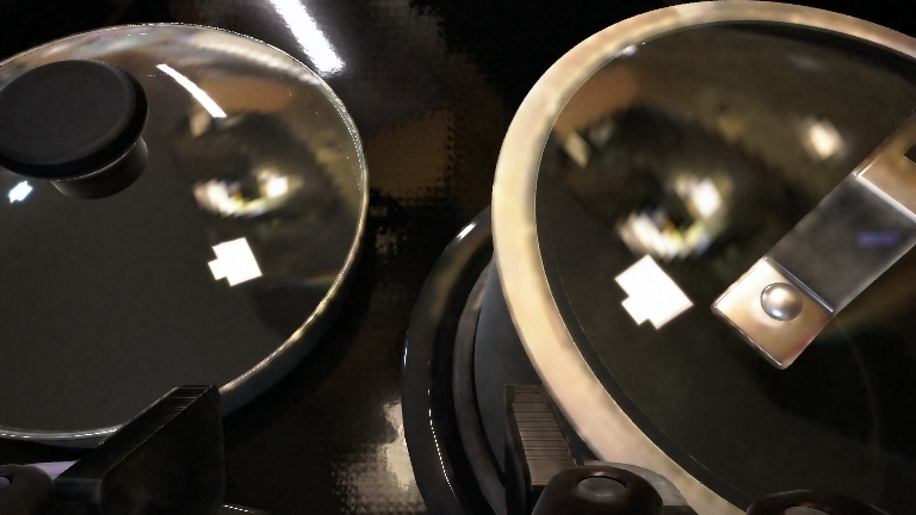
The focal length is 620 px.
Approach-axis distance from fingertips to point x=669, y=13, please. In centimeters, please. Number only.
9.3
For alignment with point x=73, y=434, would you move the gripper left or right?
left
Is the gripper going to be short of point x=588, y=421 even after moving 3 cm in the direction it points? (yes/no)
no
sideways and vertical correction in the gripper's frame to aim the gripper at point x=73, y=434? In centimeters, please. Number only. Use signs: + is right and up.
-11.4, -3.8
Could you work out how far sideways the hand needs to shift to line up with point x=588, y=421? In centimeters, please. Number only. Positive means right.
4.4
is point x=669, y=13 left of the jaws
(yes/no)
no
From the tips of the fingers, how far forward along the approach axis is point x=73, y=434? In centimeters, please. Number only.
9.5
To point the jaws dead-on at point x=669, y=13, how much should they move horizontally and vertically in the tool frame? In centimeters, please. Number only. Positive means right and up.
8.3, 10.0
